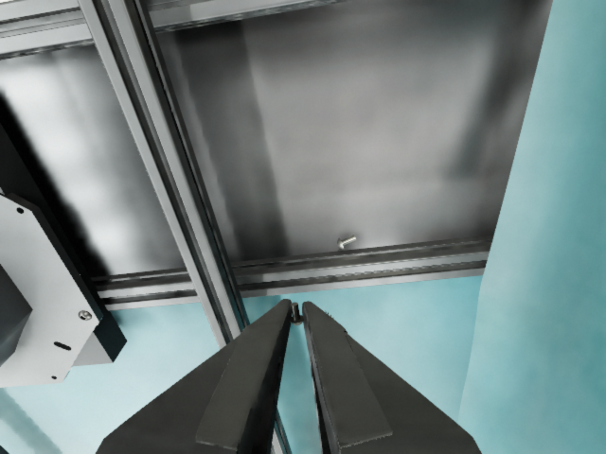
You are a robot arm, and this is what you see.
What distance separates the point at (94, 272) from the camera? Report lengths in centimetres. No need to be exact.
Around 24 cm
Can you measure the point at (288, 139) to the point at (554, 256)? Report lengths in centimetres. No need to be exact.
Around 17 cm
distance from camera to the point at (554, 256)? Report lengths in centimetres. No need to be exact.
Around 17 cm
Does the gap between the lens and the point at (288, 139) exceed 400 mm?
No
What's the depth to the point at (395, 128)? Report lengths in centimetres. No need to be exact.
Around 19 cm
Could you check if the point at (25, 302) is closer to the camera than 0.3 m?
Yes
